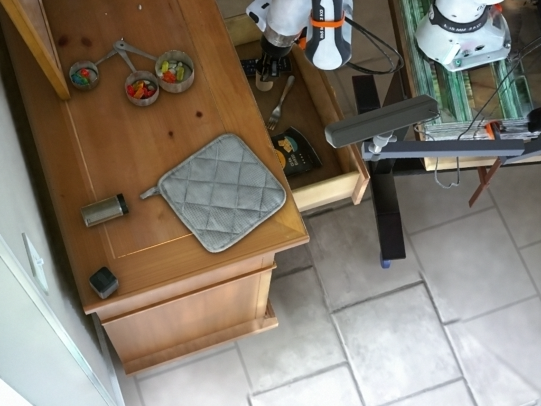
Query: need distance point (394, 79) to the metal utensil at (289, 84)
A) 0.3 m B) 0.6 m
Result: A
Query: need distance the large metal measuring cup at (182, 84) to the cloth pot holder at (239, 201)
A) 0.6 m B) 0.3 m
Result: B
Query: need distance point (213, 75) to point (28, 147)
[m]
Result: 0.5 m
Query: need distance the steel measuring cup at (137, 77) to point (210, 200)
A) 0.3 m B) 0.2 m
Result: A
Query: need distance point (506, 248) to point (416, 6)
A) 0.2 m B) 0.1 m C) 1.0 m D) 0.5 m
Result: C
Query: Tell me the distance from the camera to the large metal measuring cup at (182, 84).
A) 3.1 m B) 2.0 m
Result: B
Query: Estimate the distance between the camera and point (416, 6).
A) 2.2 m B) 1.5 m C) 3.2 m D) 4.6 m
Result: A
